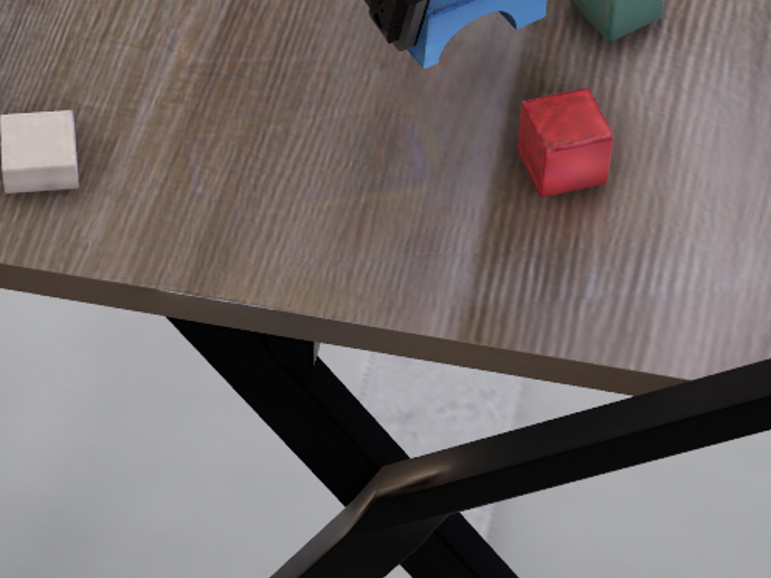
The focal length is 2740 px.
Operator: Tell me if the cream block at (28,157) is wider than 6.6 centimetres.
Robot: no
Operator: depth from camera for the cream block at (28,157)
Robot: 107.9 centimetres
